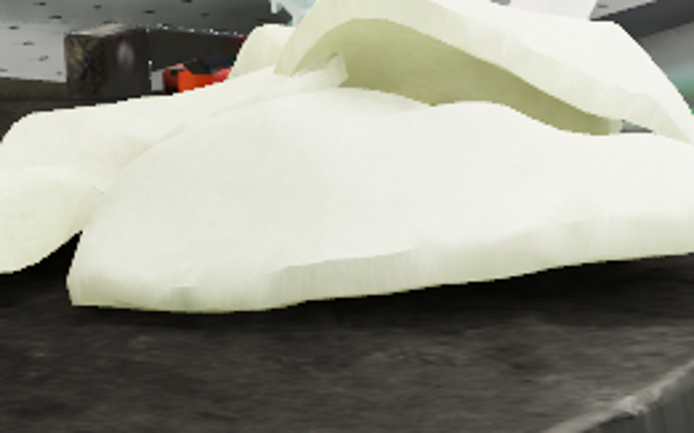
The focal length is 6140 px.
Q: Find the distance between the surface at 150,203 and the surface at 495,282. Measure in feet. Reply in plain English.
A: ~0.3 ft
Q: How far away does the surface at 495,282 sit from the point where this was shot? Measure in feet. Reply in plain English.
A: Around 5.7 ft.
Q: Give me the depth of the surface at 179,104. Measure in feet. Reply in plain English.
A: 5.9 ft or so.
Q: Can you tell how far the surface at 448,370 is from the camera? Measure in feet. Reply in plain English.
A: Depth: 5.4 ft.
Q: how far away is the surface at 692,142 from the surface at 365,83
Measure in feet. Reply in plain English.
A: About 0.4 ft apart.
